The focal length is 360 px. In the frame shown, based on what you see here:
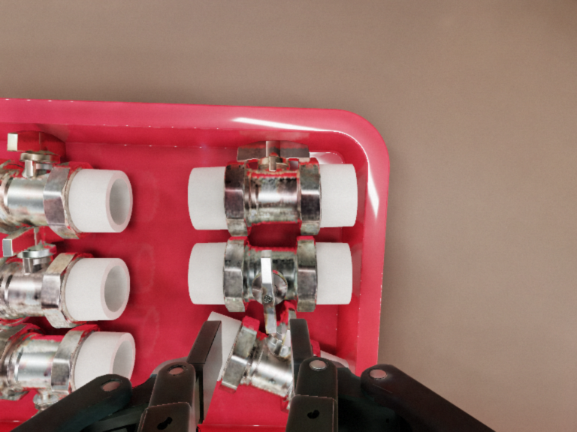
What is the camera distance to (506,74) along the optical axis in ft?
0.833

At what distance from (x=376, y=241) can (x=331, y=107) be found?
100 mm

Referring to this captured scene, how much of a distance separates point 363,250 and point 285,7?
0.569ft

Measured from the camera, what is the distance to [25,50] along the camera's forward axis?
249 millimetres

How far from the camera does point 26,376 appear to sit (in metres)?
0.230

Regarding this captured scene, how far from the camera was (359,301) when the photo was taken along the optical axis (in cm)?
24.2

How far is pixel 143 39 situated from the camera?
24.9cm

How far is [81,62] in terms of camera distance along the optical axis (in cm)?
25.0

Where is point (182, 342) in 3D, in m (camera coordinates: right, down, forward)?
(-0.080, 0.096, 0.273)

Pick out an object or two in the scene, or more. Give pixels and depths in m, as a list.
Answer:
- pipe fitting [300,280]: 0.218 m

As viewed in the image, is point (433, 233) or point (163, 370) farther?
point (433, 233)

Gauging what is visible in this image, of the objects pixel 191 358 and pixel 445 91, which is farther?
pixel 445 91

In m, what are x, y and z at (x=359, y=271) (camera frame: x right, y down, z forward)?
(0.047, 0.037, 0.241)

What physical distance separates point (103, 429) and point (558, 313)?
31.3cm

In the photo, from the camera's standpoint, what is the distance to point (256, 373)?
23.3 centimetres

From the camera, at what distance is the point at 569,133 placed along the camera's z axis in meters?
0.259

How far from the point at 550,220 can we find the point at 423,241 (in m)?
0.095

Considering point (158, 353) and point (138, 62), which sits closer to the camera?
point (138, 62)
